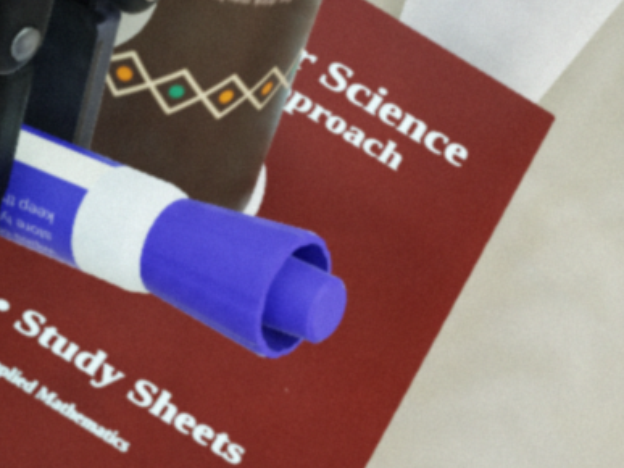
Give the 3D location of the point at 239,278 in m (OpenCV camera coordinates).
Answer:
(-0.010, 0.006, 0.273)

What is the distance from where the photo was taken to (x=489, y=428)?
0.55 m

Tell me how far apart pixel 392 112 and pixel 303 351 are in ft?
0.35

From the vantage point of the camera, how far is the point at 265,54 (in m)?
0.46

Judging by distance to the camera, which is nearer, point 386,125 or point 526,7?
point 386,125

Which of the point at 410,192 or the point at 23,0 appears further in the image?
the point at 410,192

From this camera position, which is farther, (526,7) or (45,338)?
(526,7)

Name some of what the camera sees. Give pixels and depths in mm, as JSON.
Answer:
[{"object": "marker", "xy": [50, 200], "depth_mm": 290}]

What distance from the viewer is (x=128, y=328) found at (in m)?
0.47

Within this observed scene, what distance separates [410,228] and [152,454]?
12.2cm

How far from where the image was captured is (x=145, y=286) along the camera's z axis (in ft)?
0.94

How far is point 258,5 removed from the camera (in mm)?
446

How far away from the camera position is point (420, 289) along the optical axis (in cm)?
52.1

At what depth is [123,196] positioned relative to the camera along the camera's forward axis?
0.29 meters

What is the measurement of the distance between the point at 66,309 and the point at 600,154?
25.4 centimetres

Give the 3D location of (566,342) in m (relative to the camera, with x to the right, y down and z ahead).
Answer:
(0.077, 0.033, 0.587)

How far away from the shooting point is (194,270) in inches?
10.91

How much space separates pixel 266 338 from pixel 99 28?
53 millimetres
